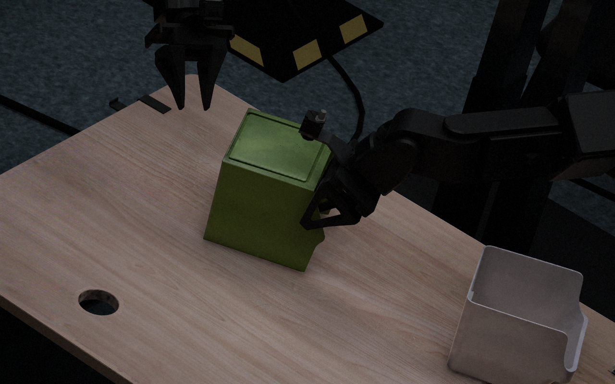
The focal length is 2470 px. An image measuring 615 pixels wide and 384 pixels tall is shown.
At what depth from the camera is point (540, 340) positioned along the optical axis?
2.996 metres

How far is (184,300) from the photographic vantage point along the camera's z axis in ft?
10.023

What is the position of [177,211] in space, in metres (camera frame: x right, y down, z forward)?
(-0.169, 0.026, 3.204)

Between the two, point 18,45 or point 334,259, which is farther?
point 18,45

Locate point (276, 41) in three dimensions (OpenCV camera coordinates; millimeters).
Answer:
(-59, -292, 4787)

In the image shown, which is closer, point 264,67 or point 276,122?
point 276,122

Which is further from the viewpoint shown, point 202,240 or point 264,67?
point 264,67

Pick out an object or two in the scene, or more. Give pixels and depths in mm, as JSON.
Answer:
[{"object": "white plastic drawer", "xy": [515, 306], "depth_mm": 3136}]

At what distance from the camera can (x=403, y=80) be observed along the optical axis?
479.3 cm

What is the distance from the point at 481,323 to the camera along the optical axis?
3.005 meters

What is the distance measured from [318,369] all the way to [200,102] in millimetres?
567

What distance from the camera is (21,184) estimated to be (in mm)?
3176

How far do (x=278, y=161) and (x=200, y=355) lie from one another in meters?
0.295

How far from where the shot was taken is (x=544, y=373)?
302.2cm

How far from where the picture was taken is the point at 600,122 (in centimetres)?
301.7

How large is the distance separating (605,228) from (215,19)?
166.1 centimetres

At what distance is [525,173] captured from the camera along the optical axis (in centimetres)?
303.0

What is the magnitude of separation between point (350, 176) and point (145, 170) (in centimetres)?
35.9
